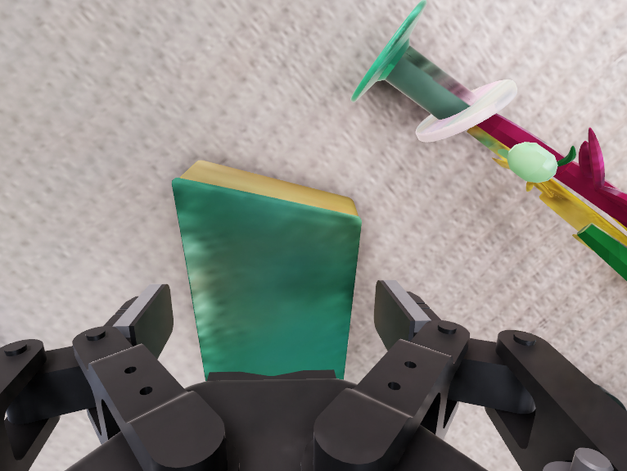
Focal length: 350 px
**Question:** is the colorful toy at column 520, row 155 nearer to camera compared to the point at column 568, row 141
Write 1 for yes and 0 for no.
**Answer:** 1

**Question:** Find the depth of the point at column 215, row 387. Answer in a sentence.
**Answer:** The distance from the camera to the point at column 215, row 387 is 7.7 cm.

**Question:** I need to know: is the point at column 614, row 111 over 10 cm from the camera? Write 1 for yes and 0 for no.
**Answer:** 1

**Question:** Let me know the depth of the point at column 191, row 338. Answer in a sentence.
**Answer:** The camera sees the point at column 191, row 338 at a depth of 18.0 cm.

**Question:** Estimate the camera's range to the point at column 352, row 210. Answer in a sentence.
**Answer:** The point at column 352, row 210 is at a depth of 15.1 cm.

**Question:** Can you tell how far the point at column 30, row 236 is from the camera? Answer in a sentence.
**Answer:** Along the camera's viewing axis, the point at column 30, row 236 is 15.7 cm out.

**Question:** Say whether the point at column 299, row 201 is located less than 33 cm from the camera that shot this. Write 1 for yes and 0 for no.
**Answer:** 1

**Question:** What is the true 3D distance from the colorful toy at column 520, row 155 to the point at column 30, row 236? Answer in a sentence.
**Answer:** The colorful toy at column 520, row 155 and the point at column 30, row 236 are 20.9 cm apart.

